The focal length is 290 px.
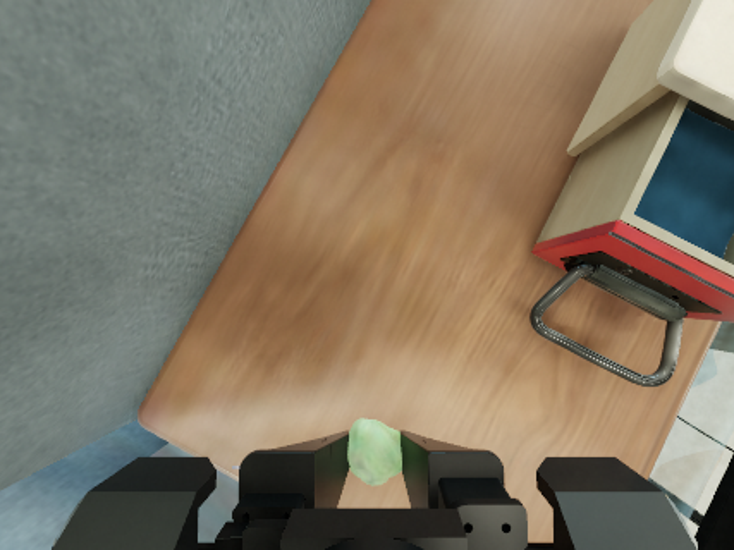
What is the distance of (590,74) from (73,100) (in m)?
0.35

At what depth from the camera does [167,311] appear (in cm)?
23.2

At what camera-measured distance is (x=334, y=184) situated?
250 mm

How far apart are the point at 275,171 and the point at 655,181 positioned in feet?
0.95

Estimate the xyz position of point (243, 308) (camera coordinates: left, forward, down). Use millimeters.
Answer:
(103, 249, 29)

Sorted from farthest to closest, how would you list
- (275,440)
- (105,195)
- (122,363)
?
(275,440), (122,363), (105,195)

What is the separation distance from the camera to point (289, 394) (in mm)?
243

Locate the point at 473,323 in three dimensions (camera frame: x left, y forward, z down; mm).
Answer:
(-91, 236, 42)

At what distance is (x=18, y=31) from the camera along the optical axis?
0.316ft

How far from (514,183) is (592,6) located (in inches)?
6.98

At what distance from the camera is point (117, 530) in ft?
0.28

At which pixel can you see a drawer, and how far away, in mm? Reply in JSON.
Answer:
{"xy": [607, 200], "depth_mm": 169}

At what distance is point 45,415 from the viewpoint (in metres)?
0.18

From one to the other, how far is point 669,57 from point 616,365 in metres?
0.19

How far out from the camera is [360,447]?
15.4 cm

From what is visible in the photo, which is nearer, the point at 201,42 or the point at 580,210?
the point at 201,42

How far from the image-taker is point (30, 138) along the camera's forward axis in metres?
0.11

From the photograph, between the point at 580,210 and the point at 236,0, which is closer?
the point at 236,0
